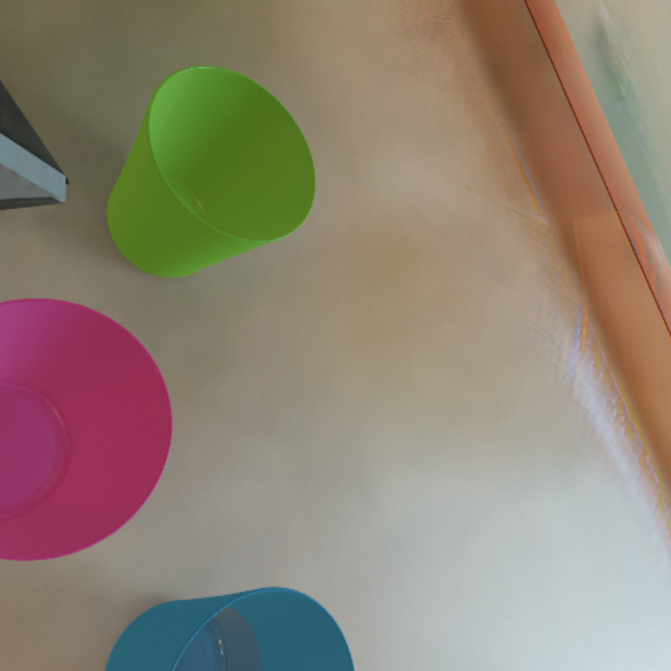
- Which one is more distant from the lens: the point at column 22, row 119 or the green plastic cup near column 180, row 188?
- The green plastic cup near column 180, row 188 is farther.
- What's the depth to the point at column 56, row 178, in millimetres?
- I'd say 137 mm.
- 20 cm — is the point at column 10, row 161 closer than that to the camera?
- yes
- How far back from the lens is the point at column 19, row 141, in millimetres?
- I'd say 126 mm.
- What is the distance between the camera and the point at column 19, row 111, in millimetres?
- Close to 126 mm.
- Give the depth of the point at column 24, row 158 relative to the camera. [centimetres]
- Depth: 12.6 cm.
